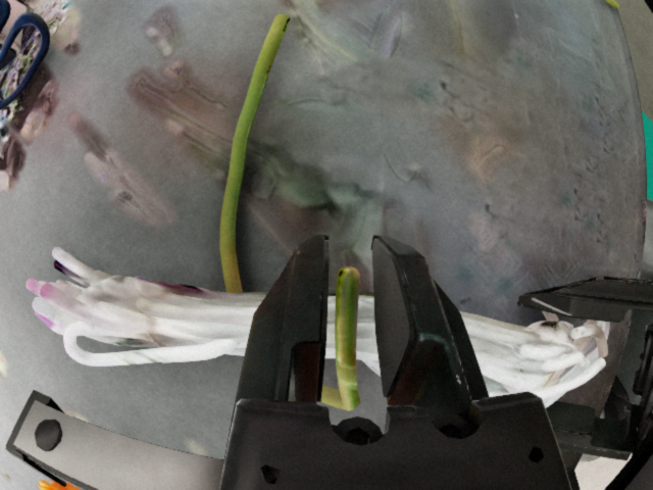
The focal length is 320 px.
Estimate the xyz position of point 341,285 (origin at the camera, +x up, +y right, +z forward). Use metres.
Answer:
(-0.012, 0.004, 0.093)

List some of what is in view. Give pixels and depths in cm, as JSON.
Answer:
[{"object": "blue scissors", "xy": [43, 30], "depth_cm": 11.6}, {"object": "yellow-green stem", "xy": [258, 89], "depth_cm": 12.0}]

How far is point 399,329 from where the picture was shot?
0.218 feet

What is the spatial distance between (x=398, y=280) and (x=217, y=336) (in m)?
0.067

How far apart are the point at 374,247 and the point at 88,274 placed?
0.127m

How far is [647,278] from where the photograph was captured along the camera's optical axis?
0.239m

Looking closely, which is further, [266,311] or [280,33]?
[280,33]

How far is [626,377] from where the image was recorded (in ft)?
0.712

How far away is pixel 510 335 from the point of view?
0.116 m

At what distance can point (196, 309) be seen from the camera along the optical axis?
10.8cm

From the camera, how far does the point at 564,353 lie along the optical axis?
11.2 centimetres

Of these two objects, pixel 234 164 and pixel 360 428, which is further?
pixel 234 164

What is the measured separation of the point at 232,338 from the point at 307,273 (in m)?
0.050

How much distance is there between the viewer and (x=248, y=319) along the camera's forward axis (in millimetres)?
108

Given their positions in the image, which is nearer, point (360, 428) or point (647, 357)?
point (360, 428)

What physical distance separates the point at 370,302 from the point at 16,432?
10.5cm

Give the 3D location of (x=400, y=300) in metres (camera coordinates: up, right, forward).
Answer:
(-0.012, 0.016, 0.068)

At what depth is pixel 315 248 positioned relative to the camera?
0.281ft
